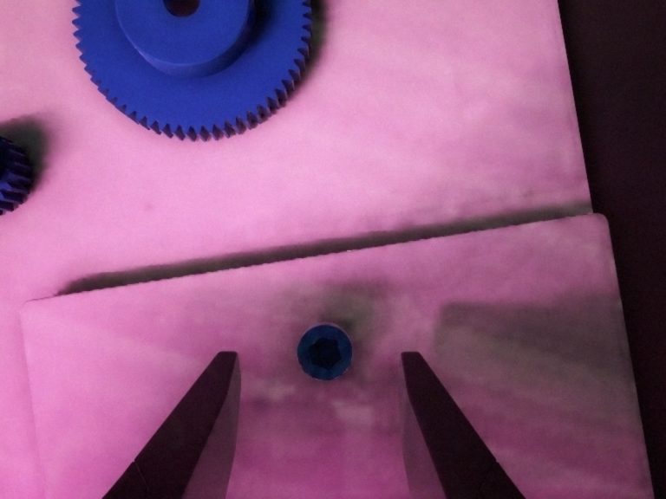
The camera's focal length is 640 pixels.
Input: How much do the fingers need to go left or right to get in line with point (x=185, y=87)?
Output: 3.5 cm to the left
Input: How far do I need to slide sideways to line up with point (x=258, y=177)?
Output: 1.7 cm to the left
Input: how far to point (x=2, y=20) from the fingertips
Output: 13.0 cm
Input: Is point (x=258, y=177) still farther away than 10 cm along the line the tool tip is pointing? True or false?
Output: false
